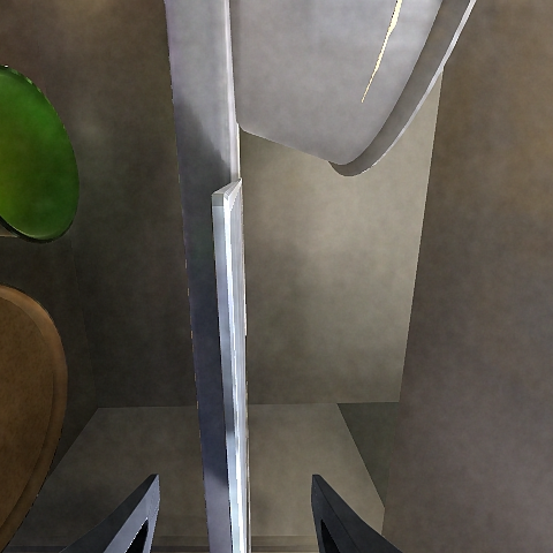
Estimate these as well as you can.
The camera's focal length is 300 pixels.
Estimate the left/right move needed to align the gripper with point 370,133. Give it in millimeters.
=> Roughly 135 millimeters to the right for point 370,133.
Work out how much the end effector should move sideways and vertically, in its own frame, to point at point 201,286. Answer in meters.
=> The in-plane displacement from the gripper axis to point 201,286 amounts to 0.031 meters to the left and 0.057 meters up.
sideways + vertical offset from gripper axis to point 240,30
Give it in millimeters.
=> It's 1 millimeter to the right and 270 millimeters up in the gripper's frame.
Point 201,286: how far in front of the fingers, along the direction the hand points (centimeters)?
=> About 13.4 centimeters.
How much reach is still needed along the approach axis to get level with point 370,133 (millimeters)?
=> It's 224 millimeters.
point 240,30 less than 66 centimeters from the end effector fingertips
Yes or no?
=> yes
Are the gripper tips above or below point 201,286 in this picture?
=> In the picture, the gripper tips are below point 201,286.
